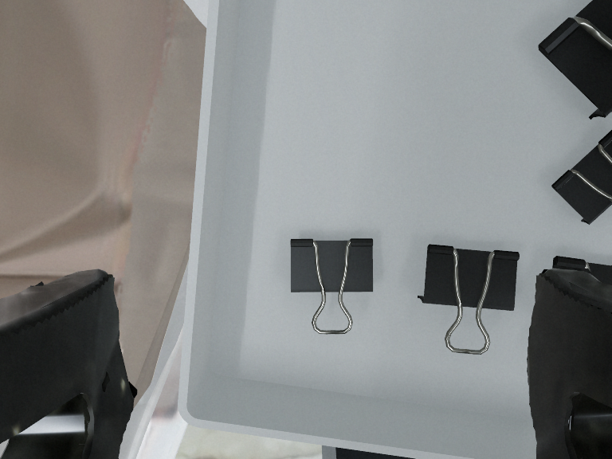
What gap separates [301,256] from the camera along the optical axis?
0.163 metres

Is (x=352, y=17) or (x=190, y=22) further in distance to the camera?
(x=190, y=22)

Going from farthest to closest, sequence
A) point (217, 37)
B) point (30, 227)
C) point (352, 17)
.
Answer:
point (30, 227)
point (352, 17)
point (217, 37)

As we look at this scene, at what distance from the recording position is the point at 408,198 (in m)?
0.165

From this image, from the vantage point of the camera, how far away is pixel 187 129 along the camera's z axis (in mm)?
289

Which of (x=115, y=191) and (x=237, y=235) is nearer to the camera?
(x=237, y=235)

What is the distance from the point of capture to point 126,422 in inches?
2.91

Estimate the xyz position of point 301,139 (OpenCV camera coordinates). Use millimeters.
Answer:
(-1, -21, 162)

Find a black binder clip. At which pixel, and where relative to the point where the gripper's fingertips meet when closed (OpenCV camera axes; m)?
[353,266], offset (0.009, -0.002, 0.086)

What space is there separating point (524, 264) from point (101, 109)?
0.595ft

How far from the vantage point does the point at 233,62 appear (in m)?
0.156

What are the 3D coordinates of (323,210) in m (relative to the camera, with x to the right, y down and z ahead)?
(0.004, -0.004, 0.166)

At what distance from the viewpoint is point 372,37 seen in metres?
0.157

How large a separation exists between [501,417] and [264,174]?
85mm

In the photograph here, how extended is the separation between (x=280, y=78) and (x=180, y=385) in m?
0.071

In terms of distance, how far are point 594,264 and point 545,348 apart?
0.102 meters

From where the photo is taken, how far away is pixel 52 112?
0.884ft

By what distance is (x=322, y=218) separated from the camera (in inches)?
6.56
